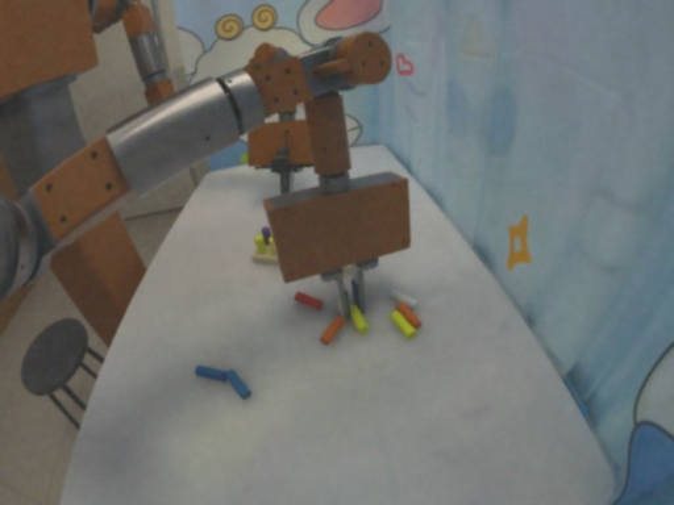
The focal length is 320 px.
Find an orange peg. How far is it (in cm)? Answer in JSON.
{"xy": [331, 336], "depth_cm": 38.6}
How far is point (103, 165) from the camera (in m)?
0.169
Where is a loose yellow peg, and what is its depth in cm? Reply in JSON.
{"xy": [396, 317], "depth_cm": 39.8}
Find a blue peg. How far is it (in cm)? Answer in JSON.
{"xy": [207, 372], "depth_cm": 34.9}
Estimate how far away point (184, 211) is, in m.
0.726
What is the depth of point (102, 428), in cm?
28.9
